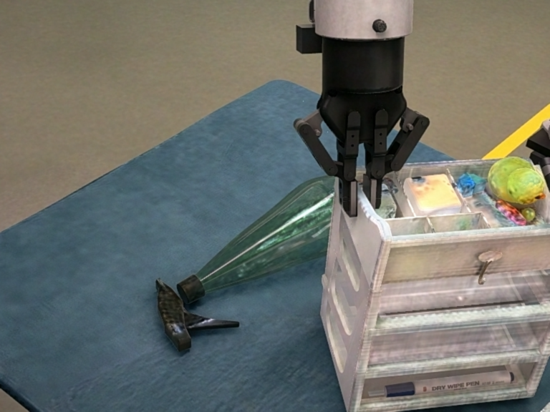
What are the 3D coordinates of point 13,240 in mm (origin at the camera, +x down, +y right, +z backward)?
(44, -334, -1130)

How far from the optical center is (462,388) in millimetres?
949

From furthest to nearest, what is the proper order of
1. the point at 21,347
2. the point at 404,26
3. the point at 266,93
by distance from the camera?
the point at 266,93
the point at 21,347
the point at 404,26

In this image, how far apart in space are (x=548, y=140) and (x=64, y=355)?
812 millimetres

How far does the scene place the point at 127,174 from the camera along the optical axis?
125.3 cm

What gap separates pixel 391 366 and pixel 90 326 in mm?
356

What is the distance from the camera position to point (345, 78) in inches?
30.95

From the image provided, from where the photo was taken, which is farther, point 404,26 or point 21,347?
point 21,347

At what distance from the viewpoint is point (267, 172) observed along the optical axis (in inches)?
50.43

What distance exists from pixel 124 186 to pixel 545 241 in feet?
2.021

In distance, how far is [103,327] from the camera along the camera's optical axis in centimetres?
102.4

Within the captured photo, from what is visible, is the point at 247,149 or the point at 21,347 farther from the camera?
the point at 247,149

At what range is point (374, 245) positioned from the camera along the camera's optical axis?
0.805m

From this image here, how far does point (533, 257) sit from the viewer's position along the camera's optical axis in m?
0.846

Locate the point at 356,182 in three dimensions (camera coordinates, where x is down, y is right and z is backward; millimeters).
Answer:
(-22, 77, -839)

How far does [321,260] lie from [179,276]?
0.604 feet

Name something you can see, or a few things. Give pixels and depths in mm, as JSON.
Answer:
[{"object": "white marker", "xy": [397, 394], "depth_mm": 934}, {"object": "green spray bottle", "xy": [304, 212], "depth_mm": 1081}, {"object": "yellow round toy", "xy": [526, 183], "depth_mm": 880}]

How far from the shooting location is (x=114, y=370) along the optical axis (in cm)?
97.7
